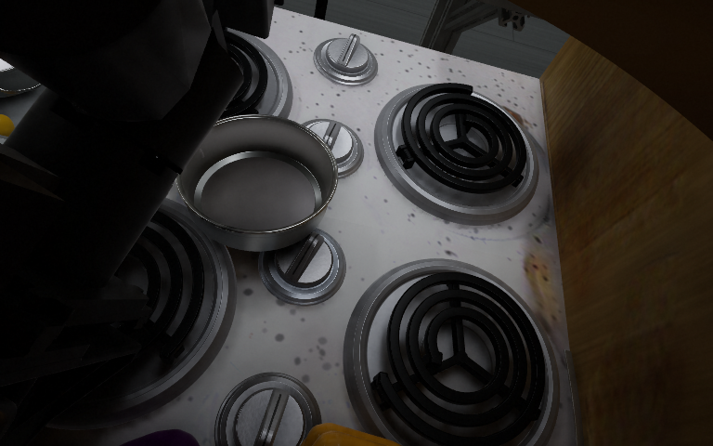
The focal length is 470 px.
Which is closer: the saucepan near (x=264, y=176), pixel (x=679, y=439)? Answer: Weighing the saucepan near (x=264, y=176) against pixel (x=679, y=439) for camera distance, the nearer is pixel (x=679, y=439).
Give the depth of pixel (x=317, y=351) relative to the camera. I need it in mm. Answer: The estimated depth of pixel (x=317, y=351) from the camera is 279 millimeters.
what is distance of the hob knob near (x=297, y=261) to the camera
I need it in mm. Answer: The camera's distance to the hob knob near (x=297, y=261) comes out to 287 millimeters.
the depth at pixel (x=524, y=203)? I need it in mm. Answer: Seen from the camera, pixel (x=524, y=203) lies at a depth of 361 millimeters.
If I'm looking through this camera, how far away is pixel (x=320, y=396)? I need it in mm. Answer: In this image, the depth of pixel (x=320, y=396) is roughly 267 millimeters.
Tell me the distance from the viewpoint to pixel (x=337, y=253). I need it in mm. Answer: The range from the camera to pixel (x=337, y=253) is 308 millimeters.
how about pixel (x=109, y=204), is it farther than 80 millimeters from the camera
Return a boolean. Answer: True
